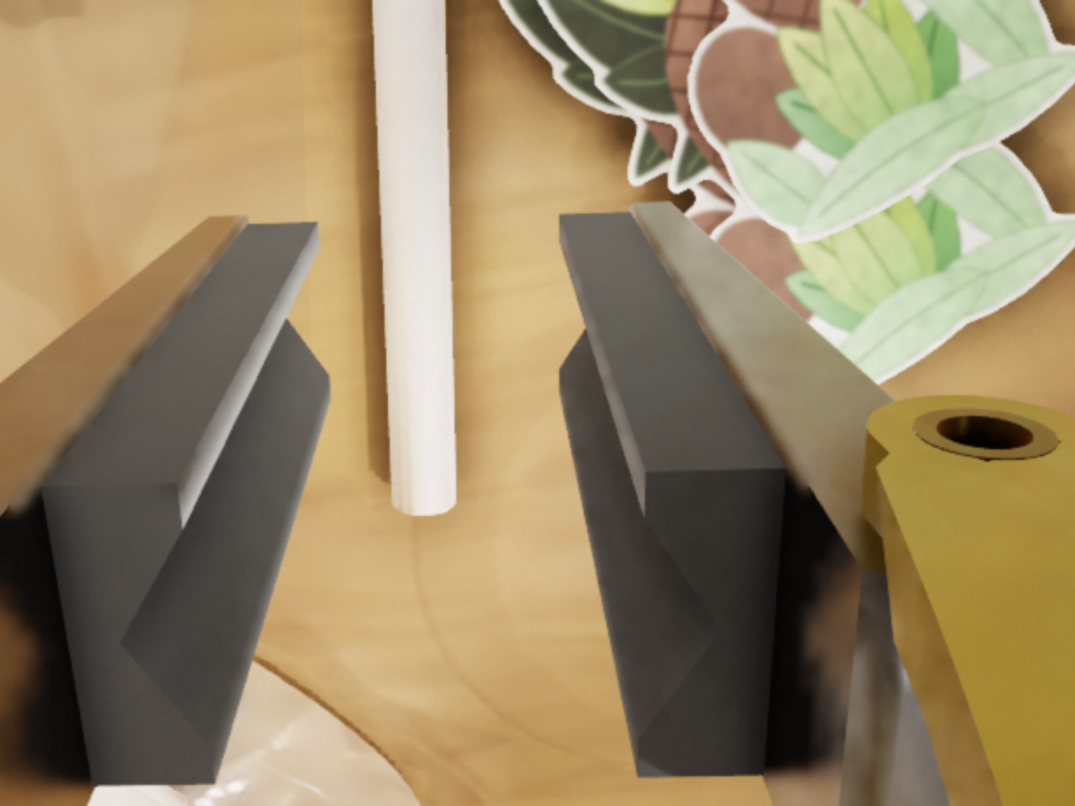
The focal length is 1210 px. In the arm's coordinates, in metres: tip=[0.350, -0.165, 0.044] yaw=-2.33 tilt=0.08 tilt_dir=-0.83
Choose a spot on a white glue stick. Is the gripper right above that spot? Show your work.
White glue stick: pixel (416, 76)
Going straight down, the gripper lands at: (448, 228)
Offset right in the image ≈ -0.004 m
Offset up in the image ≈ 0.024 m
Image right, in the arm's axes = (cos(yaw), sin(yaw)) = (cos(-2.33), sin(-2.33)) = (-0.688, -0.725)
Image up, in the arm's axes = (-sin(yaw), cos(yaw)) = (0.725, -0.688)
Move = offset right × image right + offset up × image up = -0.004 × (-0.688, -0.725) + 0.024 × (0.725, -0.688) = (0.020, -0.014) m
Target = tip + move = (0.350, -0.165) + (0.020, -0.014) = (0.370, -0.179) m
Length of the move = √(0.020² + (-0.014)²) = 0.024 m
Lined up (within 0.02 m)? 0.024 ≥ 0.02, so no
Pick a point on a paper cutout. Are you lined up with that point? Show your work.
Paper cutout: pixel (645, 152)
Going straight down, the gripper lands at: (448, 228)
Offset right in the image ≈ 0.031 m
Offset up in the image ≈ 0.011 m
Image right, in the arm's axes = (cos(yaw), sin(yaw)) = (cos(-2.33), sin(-2.33)) = (-0.688, -0.725)
Image up, in the arm's axes = (-sin(yaw), cos(yaw)) = (0.725, -0.688)
Move = offset right × image right + offset up × image up = 0.031 × (-0.688, -0.725) + 0.011 × (0.725, -0.688) = (-0.013, -0.030) m
Target = tip + move = (0.350, -0.165) + (-0.013, -0.030) = (0.337, -0.195) m
Length of the move = √((-0.013)² + (-0.030)²) = 0.033 m
Lined up (within 0.02 m)? 0.033 ≥ 0.02, so no
